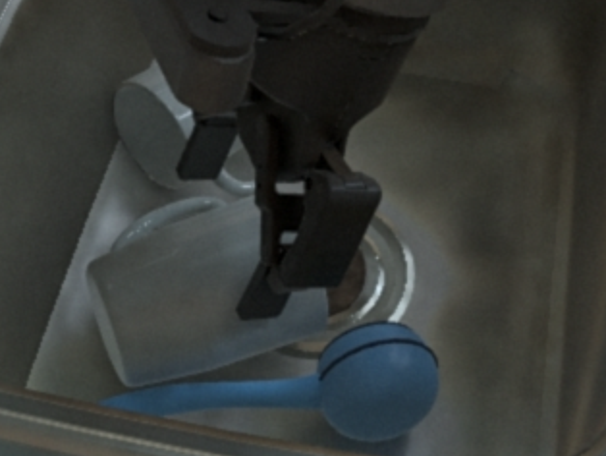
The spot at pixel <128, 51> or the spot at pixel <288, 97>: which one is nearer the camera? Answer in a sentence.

Between the spot at pixel <128, 51> and the spot at pixel <288, 97>, the one more in the foreground is the spot at pixel <288, 97>.

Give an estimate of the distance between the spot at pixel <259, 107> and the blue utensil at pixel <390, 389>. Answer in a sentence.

The spot at pixel <259, 107> and the blue utensil at pixel <390, 389> are 14.4 cm apart.

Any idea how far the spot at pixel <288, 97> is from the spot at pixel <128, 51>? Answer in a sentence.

The actual distance between the spot at pixel <288, 97> and the spot at pixel <128, 51> is close to 23.6 cm.

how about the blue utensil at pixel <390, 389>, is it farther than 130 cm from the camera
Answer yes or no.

no

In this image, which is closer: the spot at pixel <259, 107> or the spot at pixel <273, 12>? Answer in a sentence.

Of the two, the spot at pixel <259, 107> and the spot at pixel <273, 12>, the one nearest the camera is the spot at pixel <273, 12>.

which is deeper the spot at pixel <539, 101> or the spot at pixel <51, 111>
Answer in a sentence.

Looking at the spot at pixel <539, 101> and the spot at pixel <51, 111>, the one further back is the spot at pixel <539, 101>.

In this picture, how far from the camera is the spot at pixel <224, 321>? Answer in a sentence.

The camera is separated from the spot at pixel <224, 321> by 64.0 cm.

